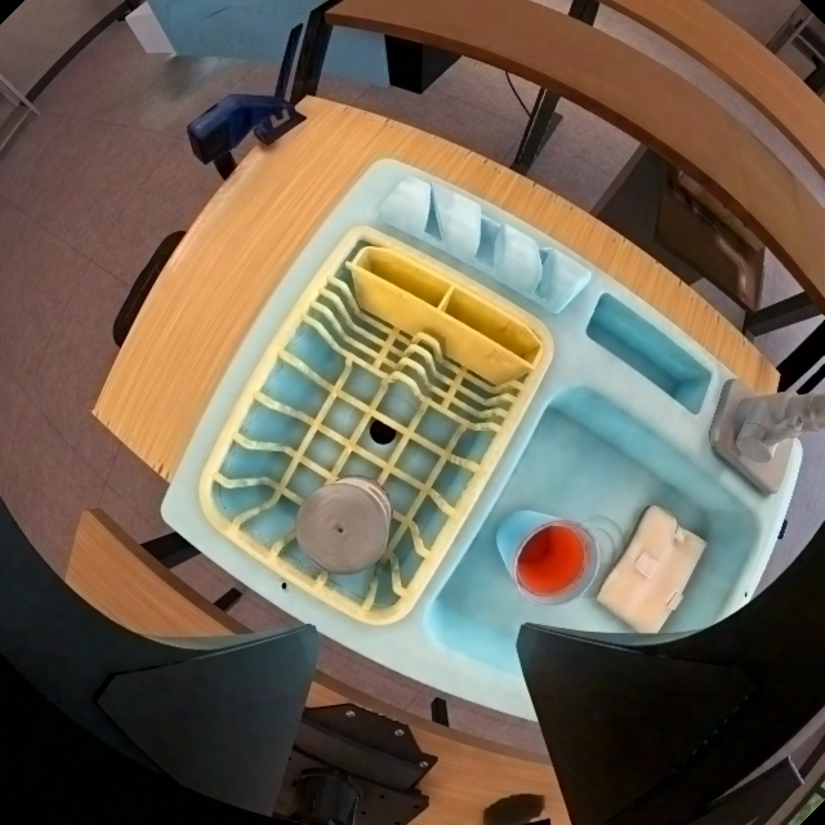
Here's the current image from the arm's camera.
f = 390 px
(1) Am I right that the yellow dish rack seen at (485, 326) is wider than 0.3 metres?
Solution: No
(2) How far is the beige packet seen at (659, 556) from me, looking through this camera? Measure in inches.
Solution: 9.0 inches
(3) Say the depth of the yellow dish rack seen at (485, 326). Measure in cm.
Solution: 21.5 centimetres
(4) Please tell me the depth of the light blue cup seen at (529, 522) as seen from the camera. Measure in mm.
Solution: 202 millimetres
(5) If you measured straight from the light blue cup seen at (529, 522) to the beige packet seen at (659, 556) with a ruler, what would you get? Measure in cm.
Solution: 12.5 centimetres
